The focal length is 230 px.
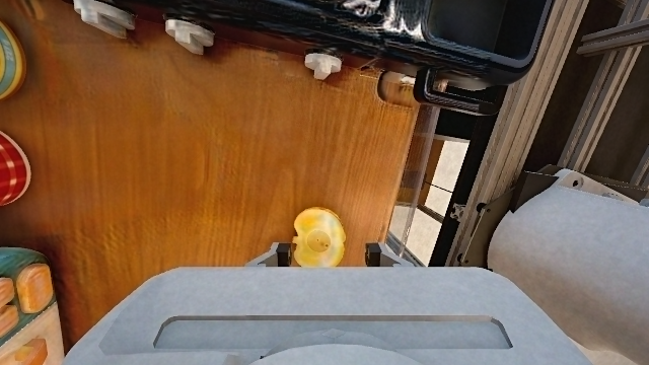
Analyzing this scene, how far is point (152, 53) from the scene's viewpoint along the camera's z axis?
169mm

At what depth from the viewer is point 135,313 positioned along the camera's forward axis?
0.322 ft

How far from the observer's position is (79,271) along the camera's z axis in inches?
7.81

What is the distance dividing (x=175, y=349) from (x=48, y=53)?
215 mm

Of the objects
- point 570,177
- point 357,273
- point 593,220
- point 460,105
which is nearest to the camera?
point 357,273

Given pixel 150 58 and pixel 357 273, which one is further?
pixel 150 58

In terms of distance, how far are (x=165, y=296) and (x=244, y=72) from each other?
162 mm

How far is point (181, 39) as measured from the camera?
5.71 inches

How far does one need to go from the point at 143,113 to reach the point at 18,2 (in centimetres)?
9.0

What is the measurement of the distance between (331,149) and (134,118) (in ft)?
0.521

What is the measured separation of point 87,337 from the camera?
0.084 m

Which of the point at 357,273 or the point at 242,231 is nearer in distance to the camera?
the point at 357,273

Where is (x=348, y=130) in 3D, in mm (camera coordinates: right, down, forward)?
(22, -49, 213)

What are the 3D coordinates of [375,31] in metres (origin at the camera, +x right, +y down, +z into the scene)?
(0.035, -0.102, 0.155)

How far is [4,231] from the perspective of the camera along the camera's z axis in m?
0.180

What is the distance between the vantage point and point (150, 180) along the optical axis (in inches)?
7.52

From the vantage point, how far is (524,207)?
257mm

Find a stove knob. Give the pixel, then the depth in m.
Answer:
[316,61], 0.165 m
